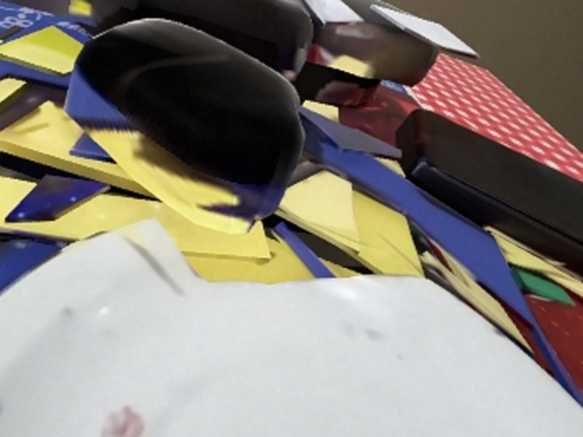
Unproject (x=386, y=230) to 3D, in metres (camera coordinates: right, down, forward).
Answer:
(0.029, 0.003, 0.167)

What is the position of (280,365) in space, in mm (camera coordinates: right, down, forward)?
(-6, 35, 105)

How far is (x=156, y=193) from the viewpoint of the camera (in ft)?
0.329

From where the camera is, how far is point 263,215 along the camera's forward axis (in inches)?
4.61

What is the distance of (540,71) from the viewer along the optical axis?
166.1 cm

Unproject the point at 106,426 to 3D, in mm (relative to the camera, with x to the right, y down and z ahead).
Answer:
(-36, 39, 73)

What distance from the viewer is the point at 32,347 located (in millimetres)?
66

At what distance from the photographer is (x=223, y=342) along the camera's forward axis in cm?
10.0

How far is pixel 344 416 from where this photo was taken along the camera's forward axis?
105mm

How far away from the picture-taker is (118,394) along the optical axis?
7.8cm

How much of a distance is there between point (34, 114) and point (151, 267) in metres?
0.063

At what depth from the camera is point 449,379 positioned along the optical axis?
0.124 m

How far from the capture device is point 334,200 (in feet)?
0.499

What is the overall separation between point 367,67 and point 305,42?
4.8cm

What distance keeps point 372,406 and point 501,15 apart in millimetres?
1709
